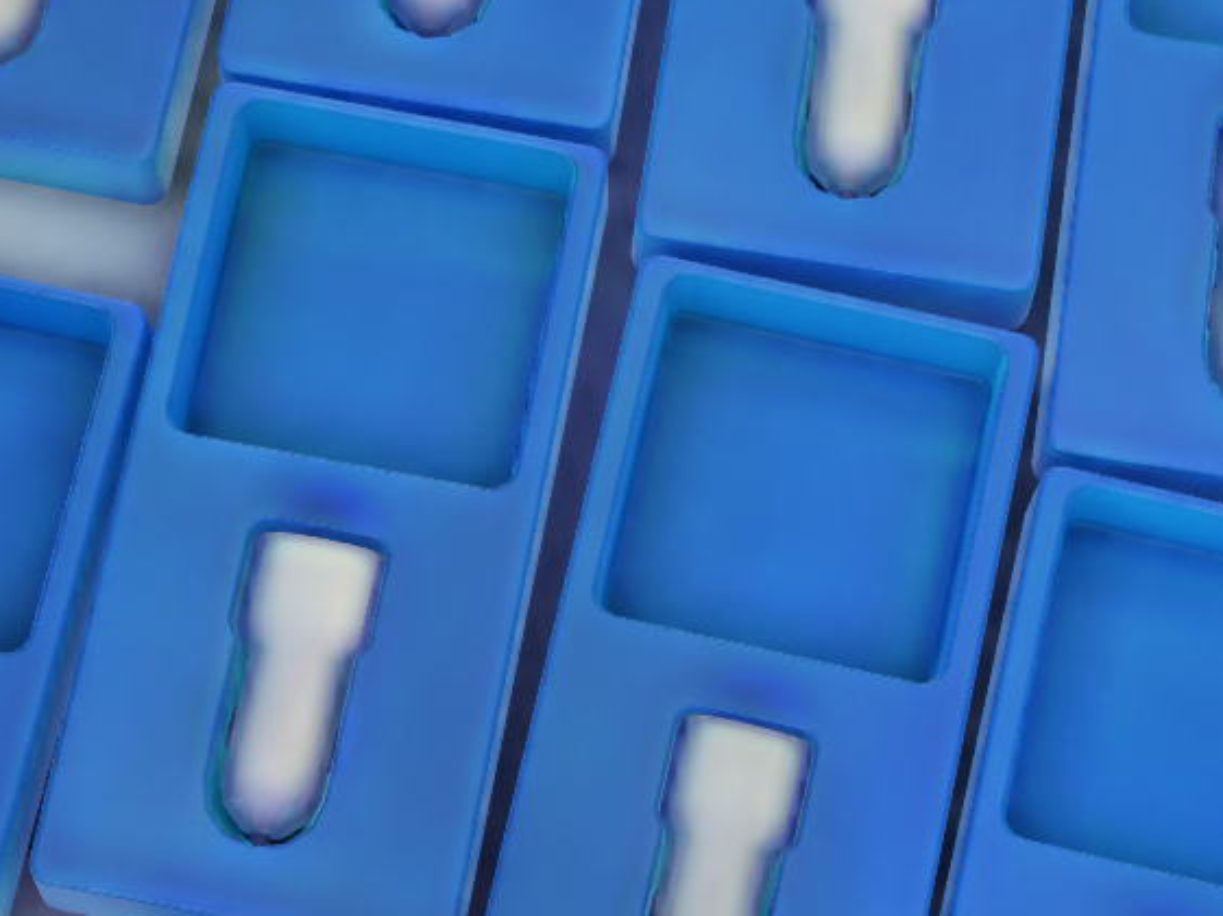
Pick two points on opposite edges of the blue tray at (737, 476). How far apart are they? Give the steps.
Actual size ≈ 7.9 cm
Edges: (564, 582), (976, 672)
Size in pixels = √((976 − 564)² + (672 − 582)²) = 422 px
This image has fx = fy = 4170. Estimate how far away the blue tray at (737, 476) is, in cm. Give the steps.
Depth = focal length × actual size ÷ size in pixels = 4170 × 7.9 ÷ 422 = 78.1 cm
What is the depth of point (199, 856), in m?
0.77
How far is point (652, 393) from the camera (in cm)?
82.1
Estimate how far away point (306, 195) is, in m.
0.83
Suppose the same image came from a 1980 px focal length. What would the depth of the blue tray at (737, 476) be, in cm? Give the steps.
Depth = focal length × actual size ÷ size in pixels = 1980 × 7.9 ÷ 422 = 37.1 cm
